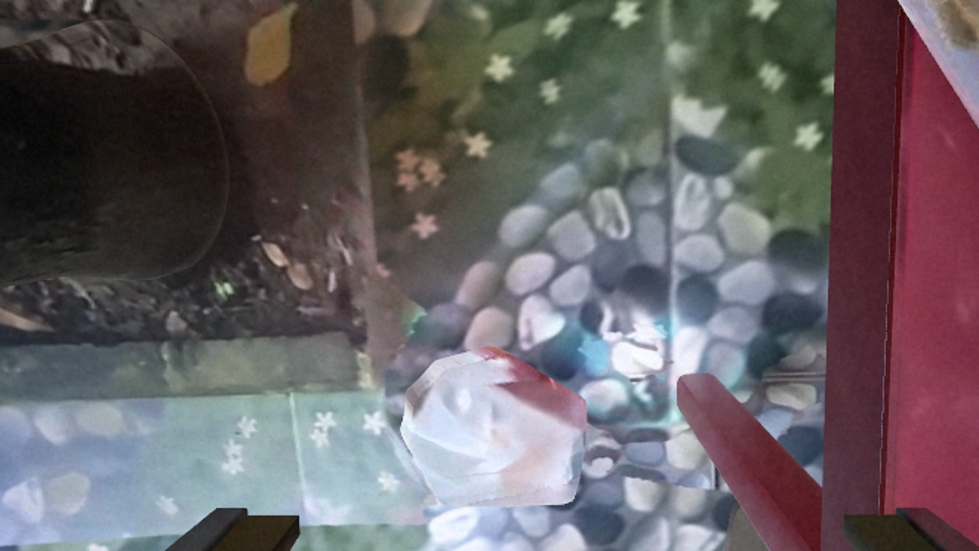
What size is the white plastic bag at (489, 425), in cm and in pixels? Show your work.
True span ≈ 15.9 cm
Edge pixels: (401, 424), (586, 428)
Span in pixels = √((586 − 401)² + (428 − 424)²) = 185 px
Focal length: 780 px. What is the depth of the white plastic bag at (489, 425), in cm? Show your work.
Distance = focal length × true span / span in pixels = 780 × 15.9 / 185 = 67.0 cm
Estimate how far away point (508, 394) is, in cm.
62.2
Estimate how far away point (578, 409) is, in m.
0.65
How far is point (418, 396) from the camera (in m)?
0.64
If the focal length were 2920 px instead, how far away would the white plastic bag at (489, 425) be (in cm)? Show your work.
Distance = focal length × true span / span in pixels = 2920 × 15.9 / 185 = 251.0 cm
